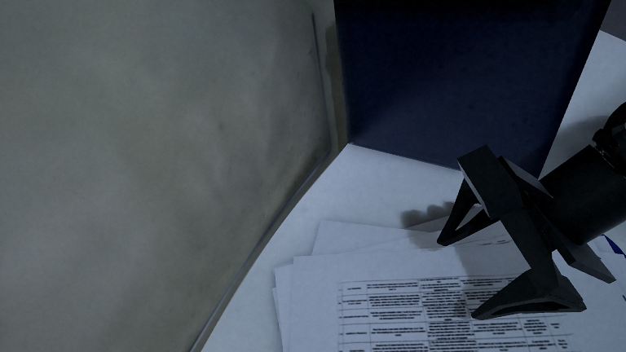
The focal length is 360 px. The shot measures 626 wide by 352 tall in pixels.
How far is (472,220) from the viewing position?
14.27 inches

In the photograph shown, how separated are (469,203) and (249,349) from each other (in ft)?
0.869

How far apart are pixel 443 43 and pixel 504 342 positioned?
0.991ft

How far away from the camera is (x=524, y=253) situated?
0.887 ft

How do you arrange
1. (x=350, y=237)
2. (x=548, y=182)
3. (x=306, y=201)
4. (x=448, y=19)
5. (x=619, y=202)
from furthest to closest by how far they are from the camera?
(x=306, y=201)
(x=350, y=237)
(x=448, y=19)
(x=548, y=182)
(x=619, y=202)

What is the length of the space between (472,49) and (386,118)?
0.145m

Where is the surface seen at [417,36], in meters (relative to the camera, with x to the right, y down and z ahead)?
(0.113, -0.151, 0.392)

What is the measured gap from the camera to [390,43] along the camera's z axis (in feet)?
1.356

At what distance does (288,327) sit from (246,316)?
54mm

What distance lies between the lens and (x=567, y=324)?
34.2 centimetres

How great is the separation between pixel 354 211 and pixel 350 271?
3.67 inches

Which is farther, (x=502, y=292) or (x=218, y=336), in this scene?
(x=218, y=336)

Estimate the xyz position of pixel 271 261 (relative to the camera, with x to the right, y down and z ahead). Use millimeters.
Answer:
(-50, 105, 445)

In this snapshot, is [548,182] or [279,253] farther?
[279,253]

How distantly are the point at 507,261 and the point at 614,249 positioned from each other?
0.119 metres

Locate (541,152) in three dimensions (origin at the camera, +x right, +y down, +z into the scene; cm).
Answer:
(26.4, -2.7, 42.0)

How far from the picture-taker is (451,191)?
47.9 cm

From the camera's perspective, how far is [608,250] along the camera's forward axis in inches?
15.42

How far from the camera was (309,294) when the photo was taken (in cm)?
39.8

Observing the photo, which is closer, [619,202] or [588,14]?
[619,202]

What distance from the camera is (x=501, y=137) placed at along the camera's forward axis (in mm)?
431

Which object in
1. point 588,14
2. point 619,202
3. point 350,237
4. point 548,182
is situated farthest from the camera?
point 350,237

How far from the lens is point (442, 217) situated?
454mm
